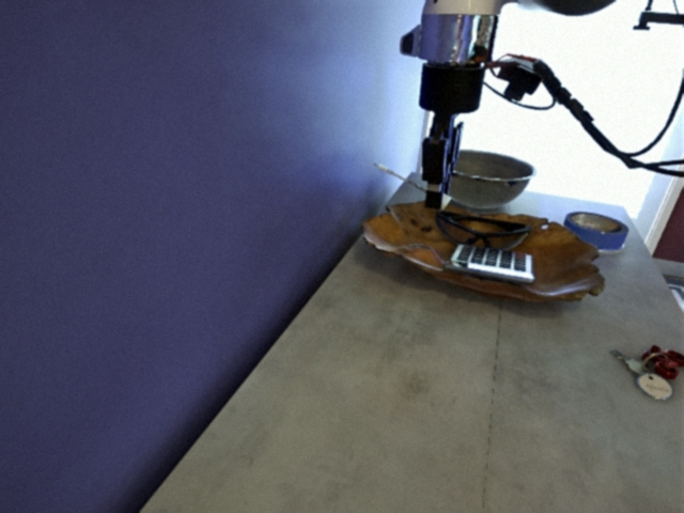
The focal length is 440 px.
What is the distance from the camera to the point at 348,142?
2.035ft

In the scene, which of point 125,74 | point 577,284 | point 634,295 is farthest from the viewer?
point 634,295

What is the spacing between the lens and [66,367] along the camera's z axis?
0.23 m

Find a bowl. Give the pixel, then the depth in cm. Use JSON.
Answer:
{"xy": [485, 189], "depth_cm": 77.5}

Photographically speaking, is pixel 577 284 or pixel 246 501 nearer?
pixel 246 501

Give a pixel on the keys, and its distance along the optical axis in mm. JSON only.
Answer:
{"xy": [654, 386], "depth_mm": 433}

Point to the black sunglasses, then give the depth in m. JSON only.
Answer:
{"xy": [457, 234], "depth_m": 0.641}

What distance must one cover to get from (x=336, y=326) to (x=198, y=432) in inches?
7.15

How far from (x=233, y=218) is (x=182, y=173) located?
0.08 metres

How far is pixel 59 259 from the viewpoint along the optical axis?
0.690 ft

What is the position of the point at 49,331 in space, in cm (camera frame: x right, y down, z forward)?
(-14.2, 3.7, 21.4)

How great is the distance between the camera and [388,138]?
0.87m

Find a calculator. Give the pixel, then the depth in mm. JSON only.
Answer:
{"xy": [468, 263], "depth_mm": 563}

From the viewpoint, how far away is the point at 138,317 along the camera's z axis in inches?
10.75

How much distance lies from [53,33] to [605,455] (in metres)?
0.46

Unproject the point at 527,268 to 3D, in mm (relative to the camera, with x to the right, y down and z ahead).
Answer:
(236, 16, 558)

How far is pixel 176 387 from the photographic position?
0.33 metres

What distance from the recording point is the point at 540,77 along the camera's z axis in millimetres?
445

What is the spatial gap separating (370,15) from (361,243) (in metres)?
0.32

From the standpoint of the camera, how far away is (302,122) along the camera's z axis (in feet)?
1.49

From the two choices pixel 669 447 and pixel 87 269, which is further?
pixel 669 447
